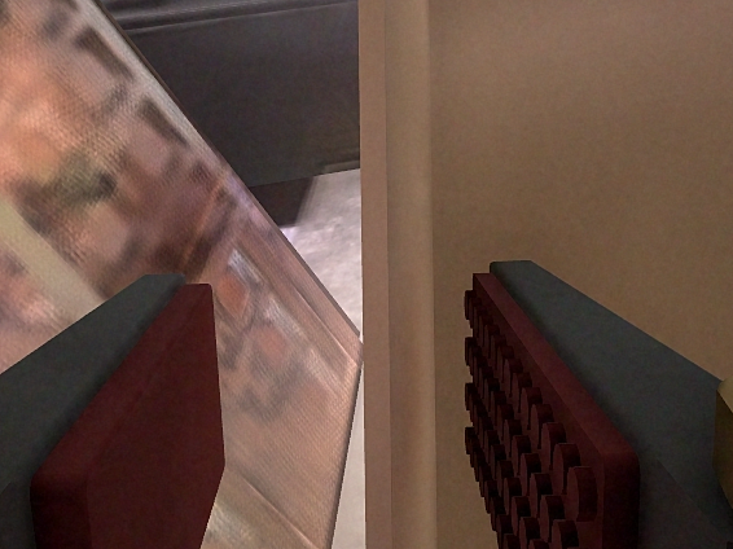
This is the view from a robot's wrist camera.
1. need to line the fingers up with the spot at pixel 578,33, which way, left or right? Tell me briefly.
Right for the spot at pixel 578,33.
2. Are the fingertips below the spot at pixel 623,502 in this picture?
No.
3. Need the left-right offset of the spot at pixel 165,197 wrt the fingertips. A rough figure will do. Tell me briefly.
Approximately 5 centimeters to the left.
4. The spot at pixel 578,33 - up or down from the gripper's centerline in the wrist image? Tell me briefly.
In the picture, up.
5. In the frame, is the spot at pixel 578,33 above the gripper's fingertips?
Yes.
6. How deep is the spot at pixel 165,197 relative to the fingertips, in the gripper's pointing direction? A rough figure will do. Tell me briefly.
Approx. 17 centimeters.
